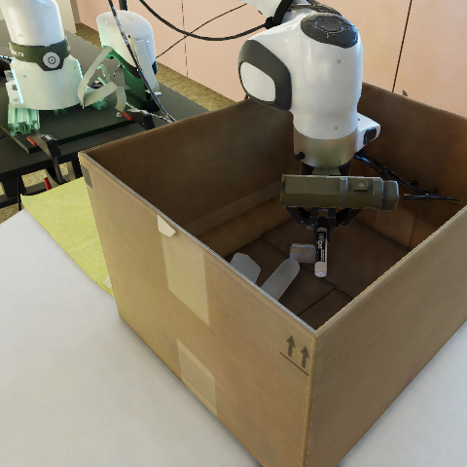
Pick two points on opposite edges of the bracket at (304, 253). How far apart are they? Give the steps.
Actual size ≈ 4.2 cm
Opposite edges: (289, 253), (314, 253)
Size in pixels = 314 − 289 = 25 px
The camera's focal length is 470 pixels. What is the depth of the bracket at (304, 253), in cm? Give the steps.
Distance from the camera = focal length × actual size / size in pixels = 470 × 4.2 / 25 = 79.0 cm
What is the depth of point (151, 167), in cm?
59.5
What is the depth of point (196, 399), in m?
0.58
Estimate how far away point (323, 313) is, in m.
0.70
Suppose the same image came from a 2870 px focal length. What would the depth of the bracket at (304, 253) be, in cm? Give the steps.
Distance from the camera = focal length × actual size / size in pixels = 2870 × 4.2 / 25 = 482.2 cm
